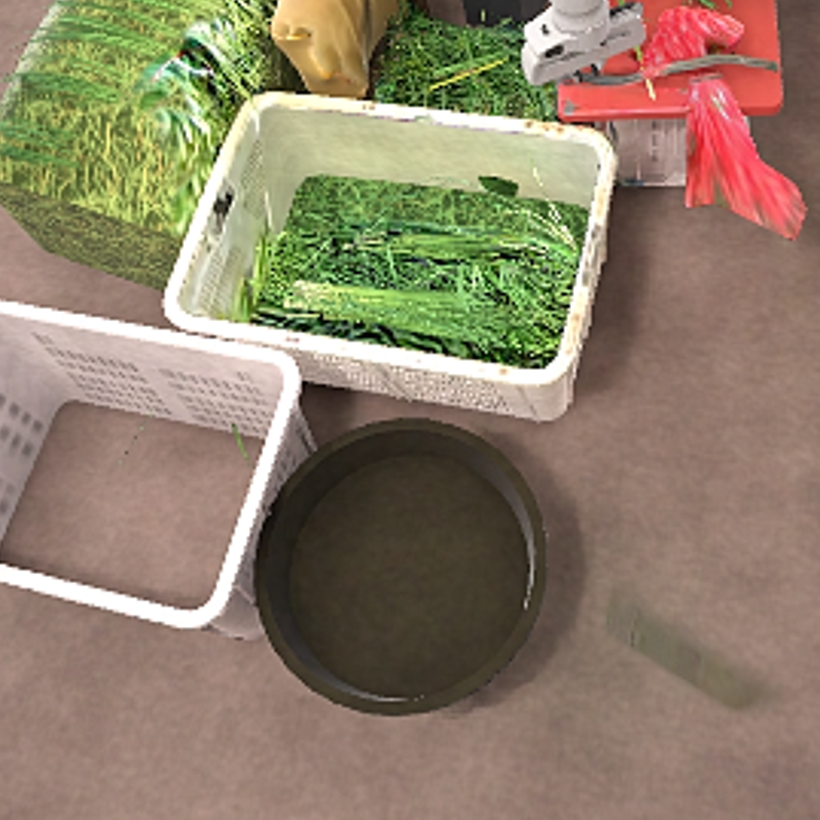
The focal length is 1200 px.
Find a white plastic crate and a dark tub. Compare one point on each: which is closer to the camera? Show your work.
White plastic crate: at (233, 211), depth ≈ 213.1 cm
Dark tub: at (367, 562), depth ≈ 190.9 cm
Compare the depths: 190.9 < 213.1
Closer to the camera: dark tub
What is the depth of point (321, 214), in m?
2.259
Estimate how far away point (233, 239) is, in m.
2.142
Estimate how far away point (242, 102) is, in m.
2.141
